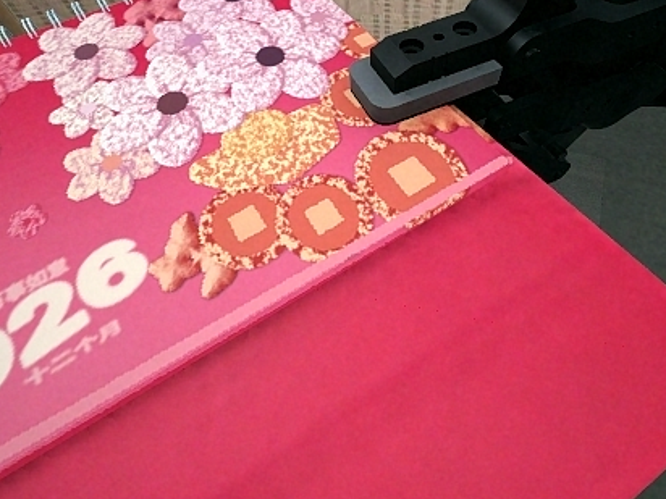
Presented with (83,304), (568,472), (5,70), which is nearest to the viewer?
(568,472)

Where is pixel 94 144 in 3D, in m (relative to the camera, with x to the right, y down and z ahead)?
(-0.065, -0.029, 0.112)

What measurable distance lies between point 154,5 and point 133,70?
0.036 meters

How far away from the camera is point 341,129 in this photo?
107 mm

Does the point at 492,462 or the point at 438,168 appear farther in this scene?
the point at 438,168

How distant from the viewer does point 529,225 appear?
92 mm

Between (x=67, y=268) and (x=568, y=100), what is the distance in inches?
5.78

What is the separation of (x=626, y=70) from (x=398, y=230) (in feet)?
0.358

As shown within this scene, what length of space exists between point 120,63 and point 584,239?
0.470 feet

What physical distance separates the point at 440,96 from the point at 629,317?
0.069 meters

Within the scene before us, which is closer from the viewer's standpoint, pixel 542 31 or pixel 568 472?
pixel 568 472

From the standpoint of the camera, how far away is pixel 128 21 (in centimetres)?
14.2

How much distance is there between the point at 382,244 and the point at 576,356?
0.045 meters

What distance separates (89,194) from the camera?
103 millimetres

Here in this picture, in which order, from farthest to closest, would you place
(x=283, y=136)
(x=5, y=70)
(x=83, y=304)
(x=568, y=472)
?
(x=5, y=70) → (x=283, y=136) → (x=83, y=304) → (x=568, y=472)

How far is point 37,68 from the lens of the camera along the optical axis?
5.18 inches

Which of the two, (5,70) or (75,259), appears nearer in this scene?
(75,259)

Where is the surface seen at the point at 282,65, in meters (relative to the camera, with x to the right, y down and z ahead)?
(-0.015, -0.057, 0.123)

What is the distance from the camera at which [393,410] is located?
74mm

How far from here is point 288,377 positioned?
0.079 meters

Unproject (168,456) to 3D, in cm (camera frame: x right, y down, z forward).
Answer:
(-3.0, 3.8, 7.4)

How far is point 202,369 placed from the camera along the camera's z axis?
0.267 feet

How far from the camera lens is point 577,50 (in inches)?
4.30
